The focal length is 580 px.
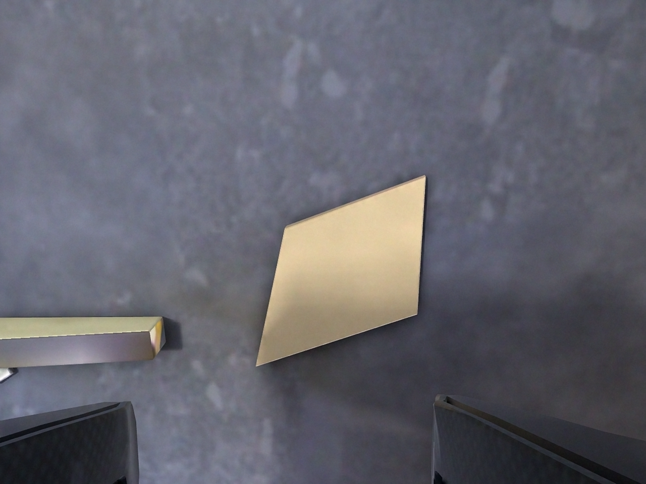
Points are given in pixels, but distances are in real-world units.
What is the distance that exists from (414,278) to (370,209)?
0.059 feet

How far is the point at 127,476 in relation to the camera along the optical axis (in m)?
0.07

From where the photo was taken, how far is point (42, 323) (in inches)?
5.36

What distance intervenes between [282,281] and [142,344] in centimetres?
3.4

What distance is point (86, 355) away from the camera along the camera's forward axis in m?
0.13

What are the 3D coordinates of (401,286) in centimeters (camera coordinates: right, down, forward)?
(1.7, 1.0, 12.7)

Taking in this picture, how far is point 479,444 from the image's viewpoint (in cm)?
5.4

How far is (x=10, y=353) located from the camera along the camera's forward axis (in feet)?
0.42

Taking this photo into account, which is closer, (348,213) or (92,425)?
(92,425)

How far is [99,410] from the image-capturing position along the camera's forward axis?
0.07 metres

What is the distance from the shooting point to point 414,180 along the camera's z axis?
122 millimetres

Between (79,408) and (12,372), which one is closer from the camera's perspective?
(79,408)

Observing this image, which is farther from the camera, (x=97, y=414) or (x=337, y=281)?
(x=337, y=281)

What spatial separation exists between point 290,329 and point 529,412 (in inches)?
2.98

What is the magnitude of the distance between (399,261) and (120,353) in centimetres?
6.5

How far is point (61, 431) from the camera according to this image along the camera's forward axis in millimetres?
55

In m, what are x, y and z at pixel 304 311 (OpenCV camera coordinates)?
(-0.004, 0.016, 0.130)
